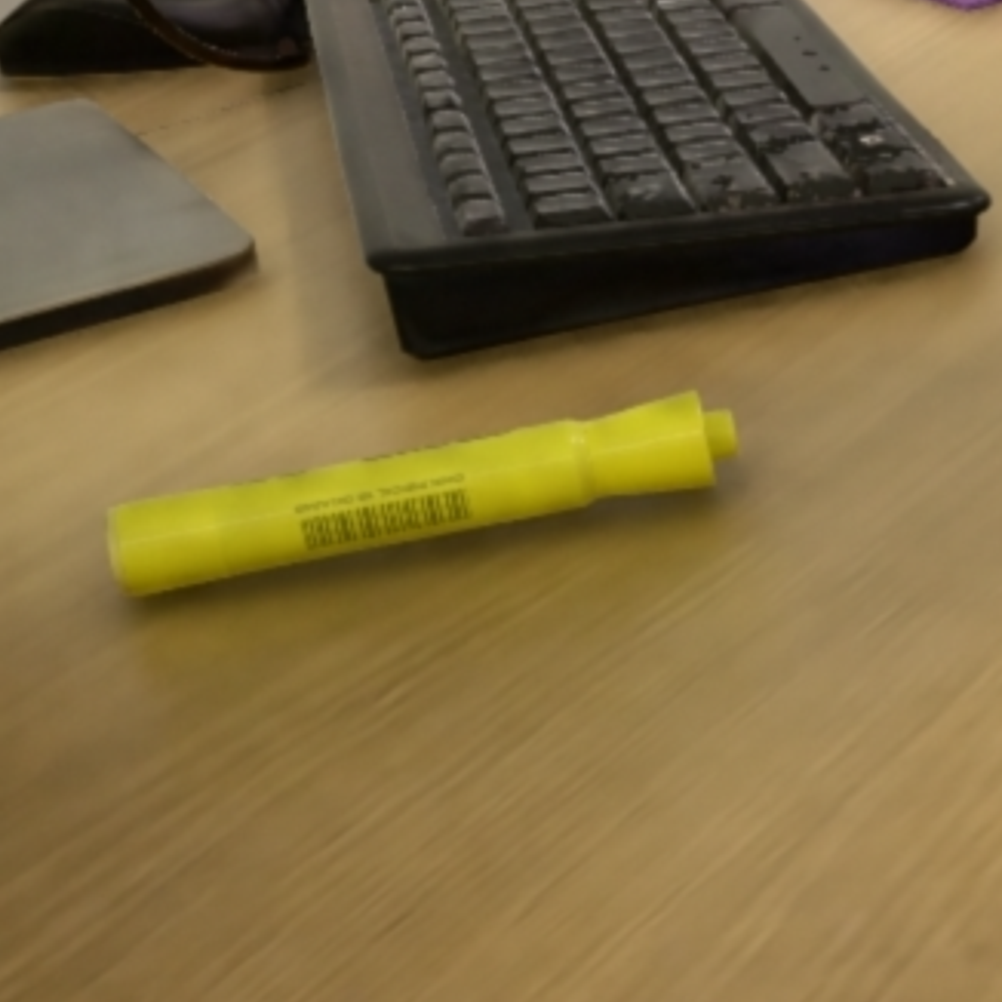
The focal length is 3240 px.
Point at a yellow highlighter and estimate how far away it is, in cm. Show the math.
Location: (152, 530)
Edge pixels: (111, 553), (589, 458)
Apparent span = √((589 - 111)² + (553 - 458)²) = 487 px
Real span ≈ 9.2 cm
Distance = focal length · real span / apparent span = 3240 · 9.2 / 487 = 61.2 cm
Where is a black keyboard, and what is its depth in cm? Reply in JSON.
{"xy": [588, 136], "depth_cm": 79.1}
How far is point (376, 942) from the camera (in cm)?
47.7
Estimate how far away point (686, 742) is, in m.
0.522
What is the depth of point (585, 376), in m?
0.700
